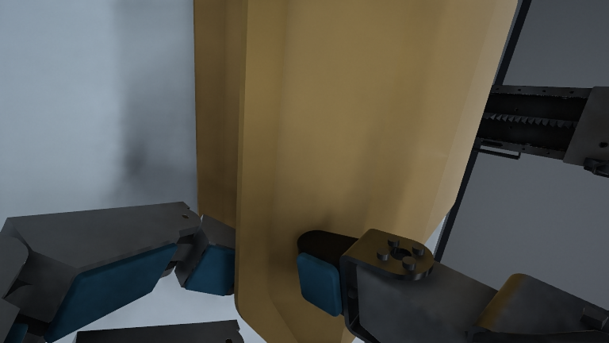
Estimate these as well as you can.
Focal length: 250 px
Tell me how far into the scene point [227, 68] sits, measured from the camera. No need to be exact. 15 centimeters.
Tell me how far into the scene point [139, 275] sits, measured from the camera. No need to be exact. 8 centimeters.
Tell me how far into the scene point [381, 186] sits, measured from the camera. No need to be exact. 12 centimeters.
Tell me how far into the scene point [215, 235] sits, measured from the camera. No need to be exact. 11 centimeters.
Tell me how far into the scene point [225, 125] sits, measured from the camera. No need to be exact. 16 centimeters.
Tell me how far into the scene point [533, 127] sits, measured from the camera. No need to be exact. 56 centimeters.
